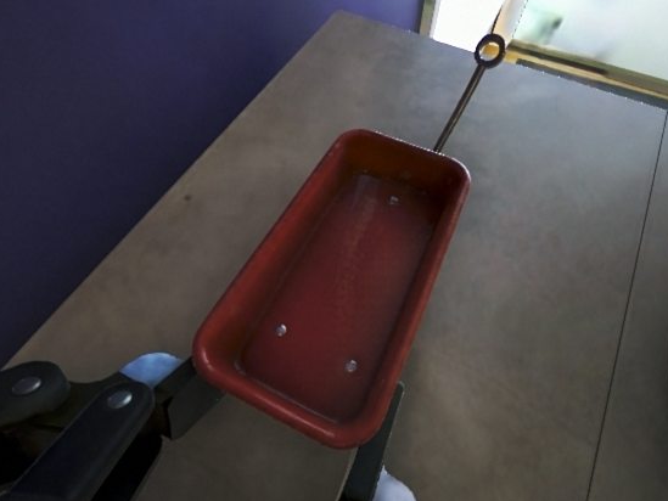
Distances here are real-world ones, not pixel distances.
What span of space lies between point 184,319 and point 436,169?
0.402 feet

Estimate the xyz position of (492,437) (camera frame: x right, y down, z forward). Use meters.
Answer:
(0.060, 0.071, 0.099)

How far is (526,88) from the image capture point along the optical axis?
0.580 ft

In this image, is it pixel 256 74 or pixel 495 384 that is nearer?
pixel 495 384

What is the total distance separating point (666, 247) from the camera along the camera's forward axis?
12.4 cm

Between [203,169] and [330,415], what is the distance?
145 mm

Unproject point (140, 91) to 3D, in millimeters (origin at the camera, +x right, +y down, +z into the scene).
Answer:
(-93, -77, 164)

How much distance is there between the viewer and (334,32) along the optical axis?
0.216m

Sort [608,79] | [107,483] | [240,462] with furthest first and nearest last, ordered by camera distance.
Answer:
[608,79] > [240,462] > [107,483]

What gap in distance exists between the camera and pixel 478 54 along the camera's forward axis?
11.2 centimetres

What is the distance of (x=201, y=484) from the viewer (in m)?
0.105

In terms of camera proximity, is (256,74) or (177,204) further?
(256,74)

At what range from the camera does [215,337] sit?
80mm

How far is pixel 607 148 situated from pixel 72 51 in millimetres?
255

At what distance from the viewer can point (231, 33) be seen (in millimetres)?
196

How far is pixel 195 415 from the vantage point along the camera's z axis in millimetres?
88

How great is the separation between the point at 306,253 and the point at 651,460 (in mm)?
147
